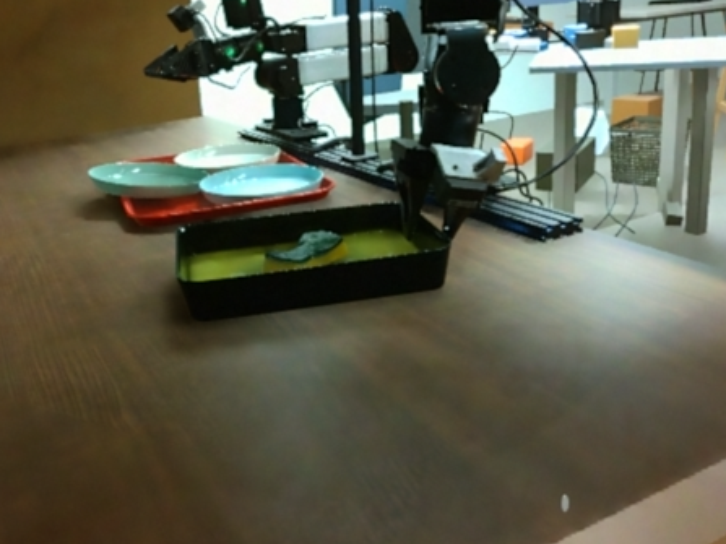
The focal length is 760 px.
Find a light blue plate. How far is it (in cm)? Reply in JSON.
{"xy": [252, 179], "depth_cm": 121.1}
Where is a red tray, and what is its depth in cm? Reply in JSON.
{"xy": [161, 207], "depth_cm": 110.8}
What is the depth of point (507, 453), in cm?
47.5
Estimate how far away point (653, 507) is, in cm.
41.8
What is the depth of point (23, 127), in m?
1.767
